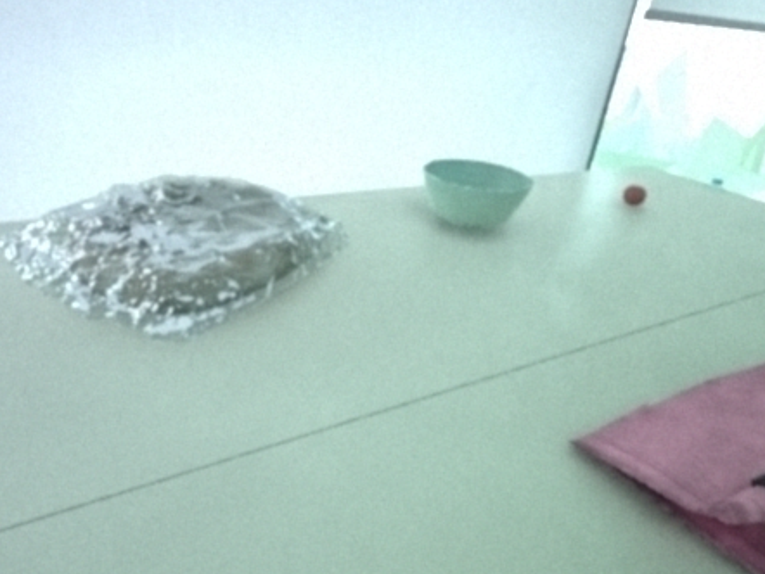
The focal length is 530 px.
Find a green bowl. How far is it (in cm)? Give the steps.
Position in the image: (464, 189)
Endpoints: (427, 193), (527, 193)
Apparent span = 527 - 427 = 100 px
Physical span ~ 11.5 cm
Depth = focal length * physical span / apparent span = 530 * 11.5 / 100 = 61.0 cm
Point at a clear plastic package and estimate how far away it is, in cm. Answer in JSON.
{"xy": [184, 274], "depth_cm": 40.3}
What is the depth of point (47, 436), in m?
0.299
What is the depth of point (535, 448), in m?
0.323
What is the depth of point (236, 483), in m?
0.282
